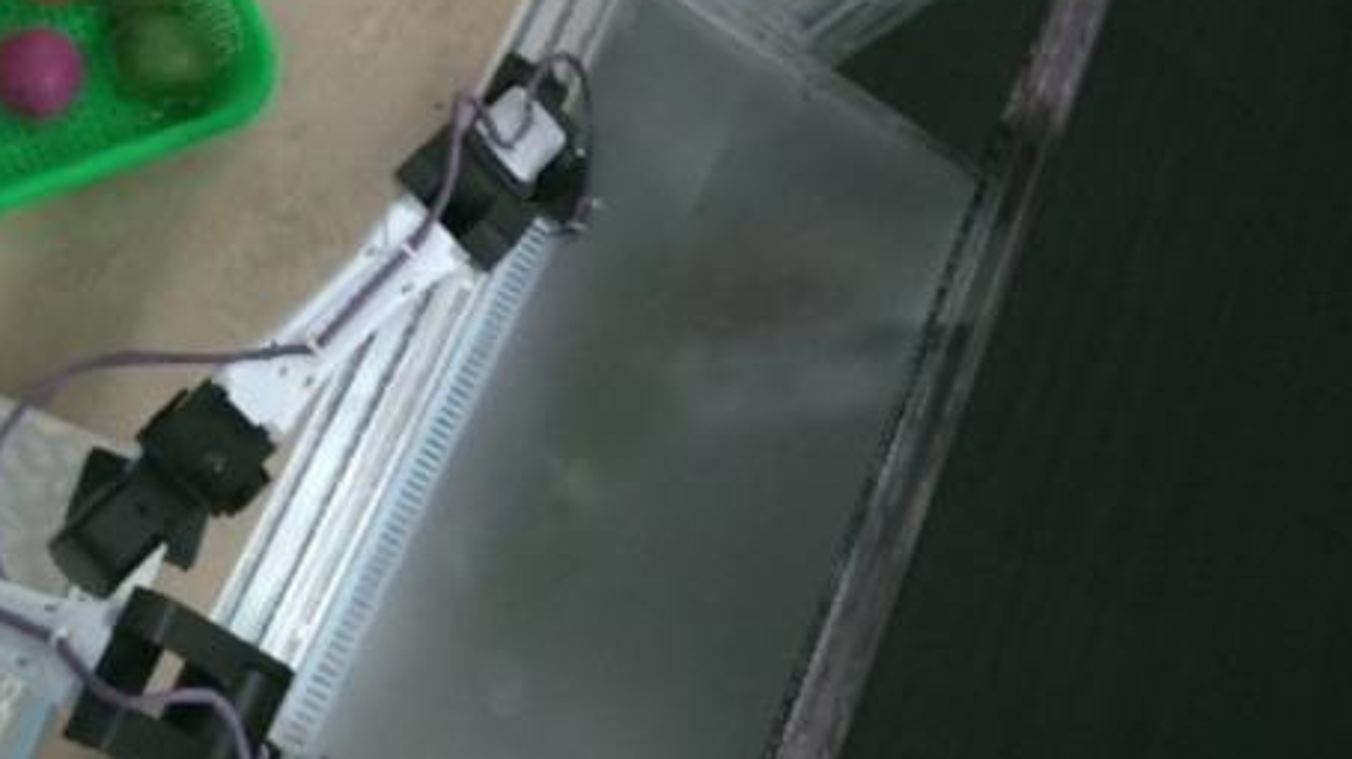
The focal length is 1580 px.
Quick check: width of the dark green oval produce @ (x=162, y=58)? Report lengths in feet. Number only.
0.3
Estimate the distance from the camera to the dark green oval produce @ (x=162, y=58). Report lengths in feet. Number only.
4.2
